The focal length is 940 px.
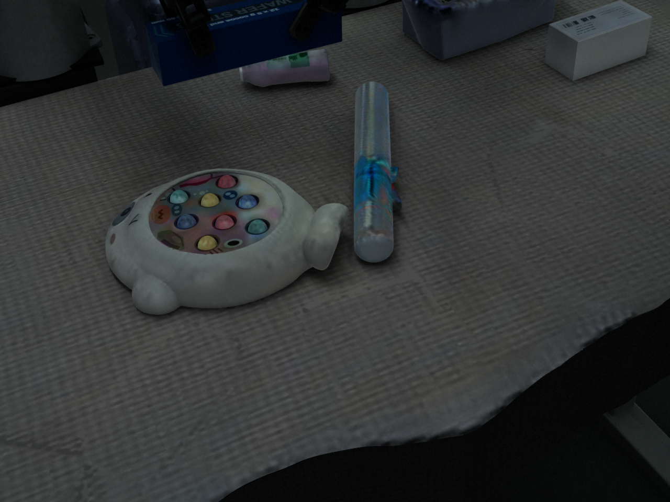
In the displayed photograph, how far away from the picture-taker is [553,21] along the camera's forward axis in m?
1.38

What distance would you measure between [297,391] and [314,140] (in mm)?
410

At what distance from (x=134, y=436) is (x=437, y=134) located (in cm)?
55.2

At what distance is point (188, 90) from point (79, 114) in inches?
5.80

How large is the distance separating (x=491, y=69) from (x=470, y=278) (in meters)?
0.43

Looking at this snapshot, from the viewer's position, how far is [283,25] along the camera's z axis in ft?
3.26

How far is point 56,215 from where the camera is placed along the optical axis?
107.3cm

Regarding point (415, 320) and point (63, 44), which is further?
point (63, 44)

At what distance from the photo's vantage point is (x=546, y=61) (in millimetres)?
1280

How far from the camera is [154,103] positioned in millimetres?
1252

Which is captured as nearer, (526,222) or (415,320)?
(415,320)

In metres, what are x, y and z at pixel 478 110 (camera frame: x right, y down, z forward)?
(0.184, -0.181, 1.201)

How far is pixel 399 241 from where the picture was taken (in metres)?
1.01

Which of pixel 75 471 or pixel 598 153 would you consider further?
pixel 598 153

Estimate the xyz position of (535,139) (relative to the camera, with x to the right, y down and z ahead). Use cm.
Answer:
(24.5, -13.6, 114.4)

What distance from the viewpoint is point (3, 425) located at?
32.97 inches

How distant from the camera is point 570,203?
3.427ft
